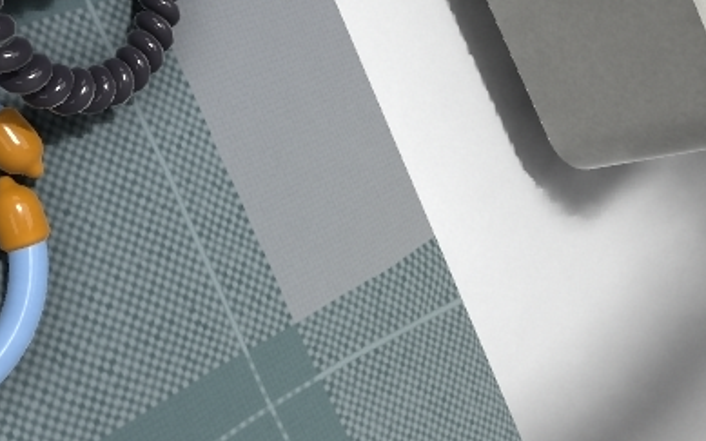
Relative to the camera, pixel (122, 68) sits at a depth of 0.143 m.
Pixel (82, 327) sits 0.147 m from the camera.
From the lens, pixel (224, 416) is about 0.161 m away.
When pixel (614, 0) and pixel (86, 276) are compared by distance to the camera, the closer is pixel (86, 276).
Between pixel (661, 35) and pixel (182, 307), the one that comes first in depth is pixel (182, 307).
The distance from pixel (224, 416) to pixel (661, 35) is 0.573 m.
